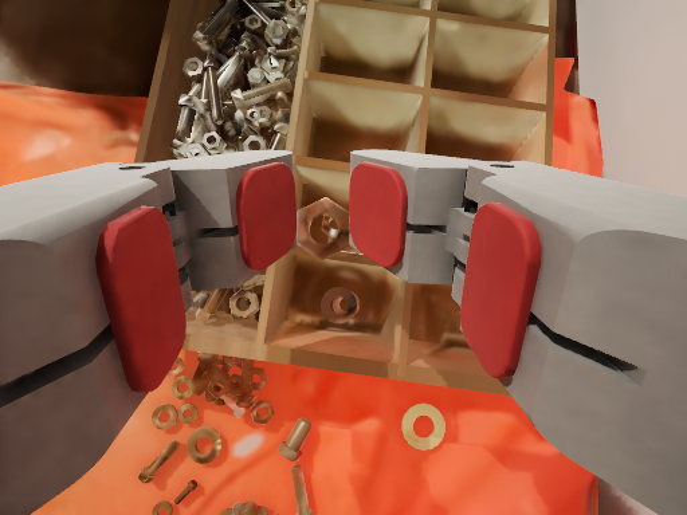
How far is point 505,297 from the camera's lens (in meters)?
0.062

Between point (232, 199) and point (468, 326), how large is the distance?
6.7 cm

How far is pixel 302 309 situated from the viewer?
0.664 feet

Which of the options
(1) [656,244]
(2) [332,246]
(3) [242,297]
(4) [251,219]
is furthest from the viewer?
(3) [242,297]

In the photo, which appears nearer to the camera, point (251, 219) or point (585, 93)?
point (251, 219)

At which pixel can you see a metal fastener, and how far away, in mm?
(285,54), 194 mm

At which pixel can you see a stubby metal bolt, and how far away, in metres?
(301, 427), 0.190 metres

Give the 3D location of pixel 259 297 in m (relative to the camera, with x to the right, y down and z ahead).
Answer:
(-0.041, 0.019, 0.180)

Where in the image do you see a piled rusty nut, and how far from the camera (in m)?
(256,415), 0.193 m

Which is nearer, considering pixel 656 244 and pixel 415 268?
pixel 656 244

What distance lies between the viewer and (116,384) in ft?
0.187

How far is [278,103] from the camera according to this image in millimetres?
199

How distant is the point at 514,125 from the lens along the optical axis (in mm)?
203

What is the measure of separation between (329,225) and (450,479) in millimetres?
153

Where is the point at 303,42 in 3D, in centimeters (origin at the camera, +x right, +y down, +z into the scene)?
(-2.0, -10.9, 18.6)

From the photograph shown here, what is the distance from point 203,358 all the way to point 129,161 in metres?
0.125

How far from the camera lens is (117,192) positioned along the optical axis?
6.1 centimetres

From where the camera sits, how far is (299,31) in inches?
8.12

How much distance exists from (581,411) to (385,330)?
140 millimetres

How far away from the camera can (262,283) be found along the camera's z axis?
18.1 cm
